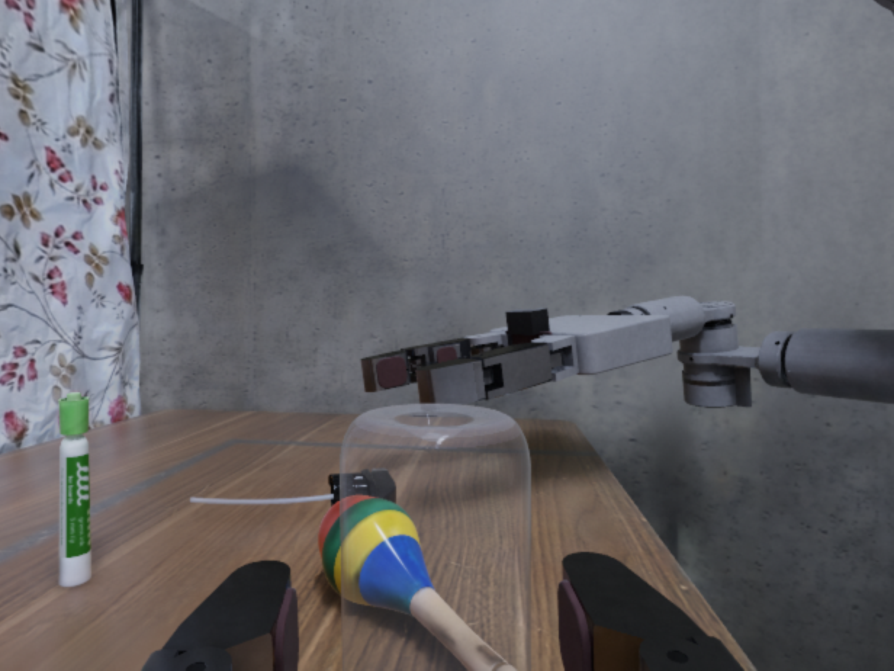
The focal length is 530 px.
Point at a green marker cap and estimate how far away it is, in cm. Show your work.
Pixel: (70, 414)
Edge pixels: (73, 392), (73, 434)
Size in the image = 434 - 392 = 42 px
Physical size ≈ 2.7 cm
Depth = focal length * physical size / size in the image = 530 * 2.7 / 42 = 34.1 cm
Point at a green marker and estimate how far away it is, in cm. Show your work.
Pixel: (76, 480)
Edge pixels: (74, 434), (74, 586)
Size in the image = 586 - 434 = 152 px
Physical size ≈ 9.6 cm
Depth = focal length * physical size / size in the image = 530 * 9.6 / 152 = 33.5 cm
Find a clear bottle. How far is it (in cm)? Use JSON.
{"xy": [434, 533], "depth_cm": 14.1}
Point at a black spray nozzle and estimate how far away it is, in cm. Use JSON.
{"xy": [335, 498], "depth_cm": 44.8}
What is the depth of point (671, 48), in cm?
85.7
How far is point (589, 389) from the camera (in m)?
0.878
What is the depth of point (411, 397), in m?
0.934
